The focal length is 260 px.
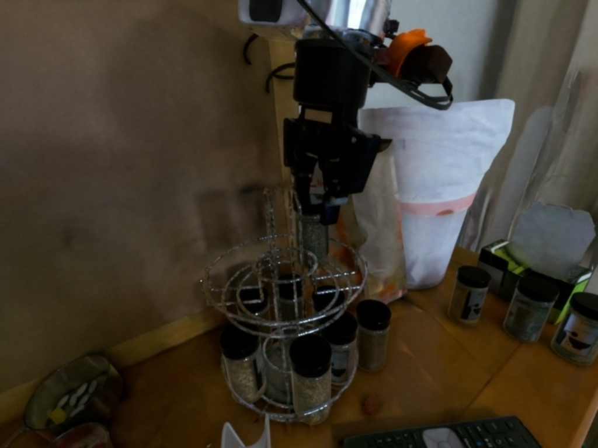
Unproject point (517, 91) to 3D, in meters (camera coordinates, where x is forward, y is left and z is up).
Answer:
(0.815, -0.678, 0.413)

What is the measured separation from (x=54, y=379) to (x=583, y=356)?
685mm

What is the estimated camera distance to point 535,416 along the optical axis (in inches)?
11.85

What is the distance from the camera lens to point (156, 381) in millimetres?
359

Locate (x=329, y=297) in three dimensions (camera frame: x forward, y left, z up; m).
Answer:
(0.347, -0.040, -0.098)

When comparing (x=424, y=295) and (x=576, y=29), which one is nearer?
(x=424, y=295)

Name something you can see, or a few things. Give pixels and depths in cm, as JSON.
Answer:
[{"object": "herb jar", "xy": [572, 336], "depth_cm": 35.1}, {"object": "silver wire stand", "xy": [280, 394], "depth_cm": 33.0}]

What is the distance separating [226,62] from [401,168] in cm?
29.7

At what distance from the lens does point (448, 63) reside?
0.253m

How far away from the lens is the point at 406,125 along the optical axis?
38.3 centimetres

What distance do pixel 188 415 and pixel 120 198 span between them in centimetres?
27.8

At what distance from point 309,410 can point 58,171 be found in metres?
0.371

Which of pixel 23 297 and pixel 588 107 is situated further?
pixel 588 107

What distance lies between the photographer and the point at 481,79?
3.033 ft

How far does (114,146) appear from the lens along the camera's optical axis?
12.08 inches

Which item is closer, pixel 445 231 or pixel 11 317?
pixel 11 317

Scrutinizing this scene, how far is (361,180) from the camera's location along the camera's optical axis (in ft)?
0.828

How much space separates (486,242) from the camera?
39.65 inches
